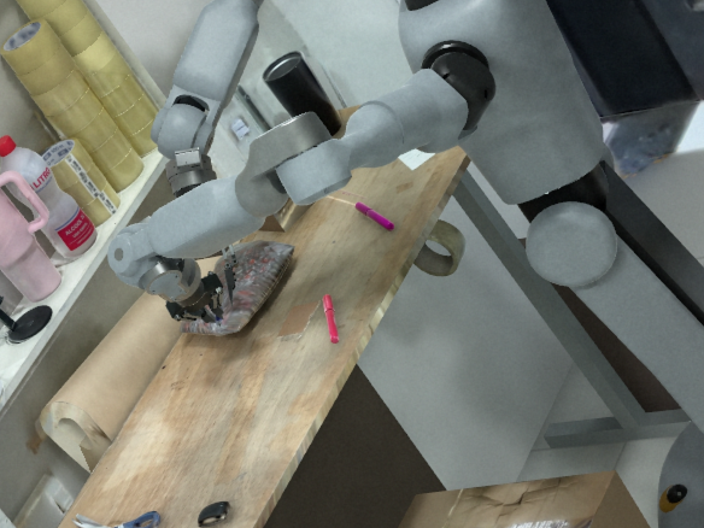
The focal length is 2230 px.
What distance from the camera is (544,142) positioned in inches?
135.42

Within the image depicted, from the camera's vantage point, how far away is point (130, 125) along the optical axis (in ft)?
13.141

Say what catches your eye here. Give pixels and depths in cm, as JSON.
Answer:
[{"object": "black stand", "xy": [29, 320], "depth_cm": 375.9}, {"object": "black tumbler", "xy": [306, 86], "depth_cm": 412.8}]

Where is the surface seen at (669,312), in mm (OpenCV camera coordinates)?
(512, 79, 3592)

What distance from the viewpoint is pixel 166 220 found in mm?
3128

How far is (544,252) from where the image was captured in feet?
11.499

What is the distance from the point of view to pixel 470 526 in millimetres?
3645

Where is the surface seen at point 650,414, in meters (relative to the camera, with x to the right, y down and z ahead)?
(0.612, 0.308, 4.566)

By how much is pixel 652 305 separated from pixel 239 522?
769mm

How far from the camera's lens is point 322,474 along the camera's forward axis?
4.219m

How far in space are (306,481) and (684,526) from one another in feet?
2.406

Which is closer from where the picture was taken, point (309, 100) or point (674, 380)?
point (674, 380)

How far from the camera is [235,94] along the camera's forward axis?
4.175 m

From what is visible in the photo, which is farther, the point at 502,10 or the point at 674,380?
the point at 674,380

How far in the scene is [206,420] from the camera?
3.625m

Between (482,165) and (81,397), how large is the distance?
0.804 meters

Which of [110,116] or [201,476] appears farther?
[110,116]

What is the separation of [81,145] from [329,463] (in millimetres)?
808
